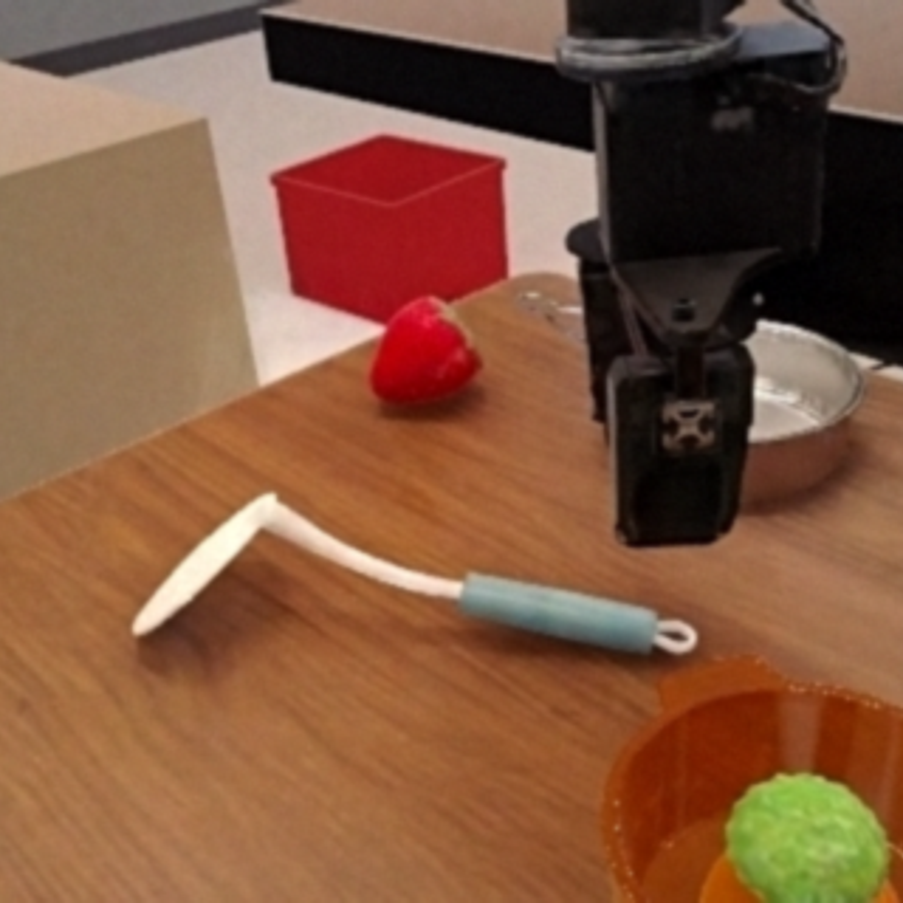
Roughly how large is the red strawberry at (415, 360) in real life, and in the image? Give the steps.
Physical size: about 4.4 cm
Edge pixels: (375, 392), (462, 324)
Size in pixels = sqrt((462 - 375)^2 + (392 - 324)^2) = 110 px
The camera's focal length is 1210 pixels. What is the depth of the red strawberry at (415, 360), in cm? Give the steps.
Depth = focal length * physical size / size in pixels = 1210 * 4.4 / 110 = 48.4 cm
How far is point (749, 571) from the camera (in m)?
0.38
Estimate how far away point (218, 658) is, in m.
0.36
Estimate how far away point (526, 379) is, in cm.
50.4
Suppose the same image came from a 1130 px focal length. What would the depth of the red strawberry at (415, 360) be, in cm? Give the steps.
Depth = focal length * physical size / size in pixels = 1130 * 4.4 / 110 = 45.2 cm
